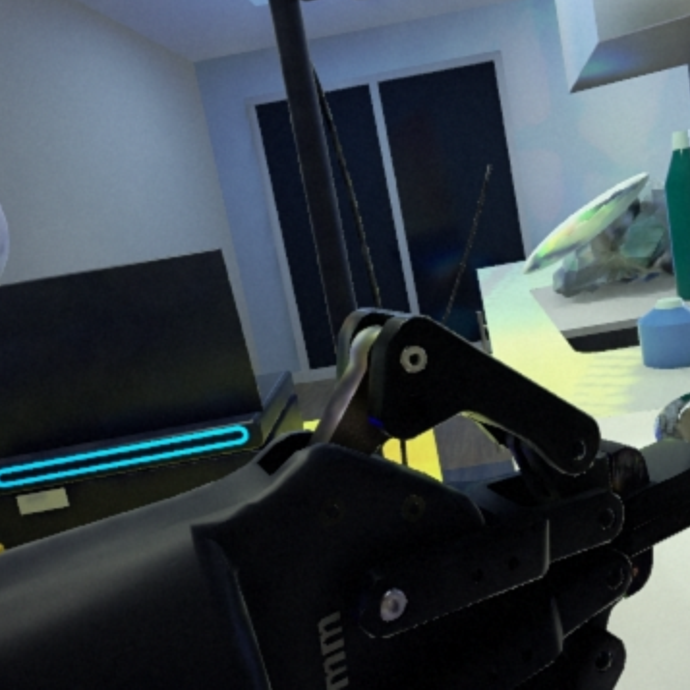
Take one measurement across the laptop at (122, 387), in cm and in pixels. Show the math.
Actual size ≈ 25.5 cm
Edge pixels: (100, 266), (137, 469)
Size in the image = √((137 − 100)² + (469 − 266)²) = 206 px
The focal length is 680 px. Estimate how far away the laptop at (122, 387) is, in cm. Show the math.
Distance = focal length × actual size ÷ size in the image = 680 × 25.5 ÷ 206 = 84.2 cm
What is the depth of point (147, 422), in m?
0.875
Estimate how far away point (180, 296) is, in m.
0.829
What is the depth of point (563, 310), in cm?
108.9
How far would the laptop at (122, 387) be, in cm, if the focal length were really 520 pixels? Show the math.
Distance = focal length × actual size ÷ size in the image = 520 × 25.5 ÷ 206 = 64.4 cm
